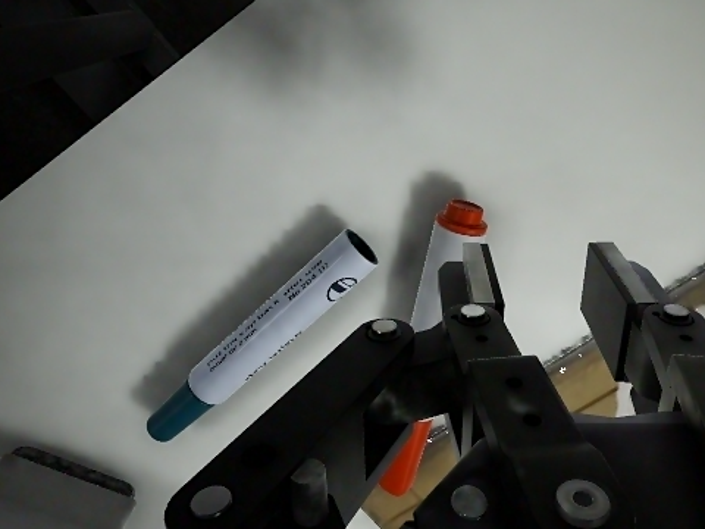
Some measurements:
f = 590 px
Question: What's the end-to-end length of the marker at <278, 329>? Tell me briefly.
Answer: Maybe 91 mm.

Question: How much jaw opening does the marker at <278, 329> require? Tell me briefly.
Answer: About 18 mm.

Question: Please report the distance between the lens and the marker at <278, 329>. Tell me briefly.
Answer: Close to 228 mm.

